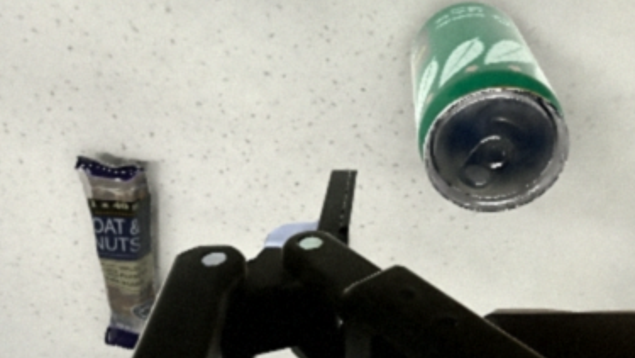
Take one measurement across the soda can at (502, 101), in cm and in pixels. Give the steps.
Actual span ≈ 5.2 cm
Opposite edges: (416, 121), (553, 90)
Span in the image = √((553 − 416)² + (121 − 90)²) = 140 px
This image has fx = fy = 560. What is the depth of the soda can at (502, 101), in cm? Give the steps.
Distance = focal length × actual span / span in the image = 560 × 5.2 / 140 = 20.8 cm
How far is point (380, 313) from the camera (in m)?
0.090
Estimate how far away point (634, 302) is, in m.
0.393
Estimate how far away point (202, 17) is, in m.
0.289
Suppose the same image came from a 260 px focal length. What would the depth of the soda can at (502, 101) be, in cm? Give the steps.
Distance = focal length × actual span / span in the image = 260 × 5.2 / 140 = 9.7 cm
